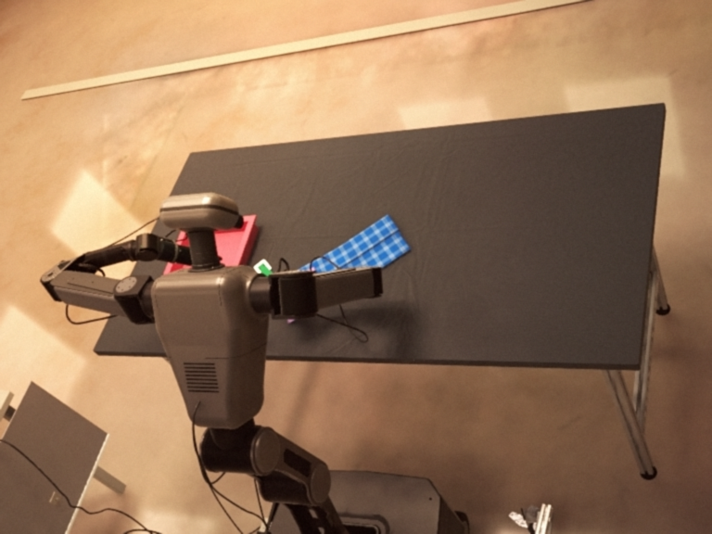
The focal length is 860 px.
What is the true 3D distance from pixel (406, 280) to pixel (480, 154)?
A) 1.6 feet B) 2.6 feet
A
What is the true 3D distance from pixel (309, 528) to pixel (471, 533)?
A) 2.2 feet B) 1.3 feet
A
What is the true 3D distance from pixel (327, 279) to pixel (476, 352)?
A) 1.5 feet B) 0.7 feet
A
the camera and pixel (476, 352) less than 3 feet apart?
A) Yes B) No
B
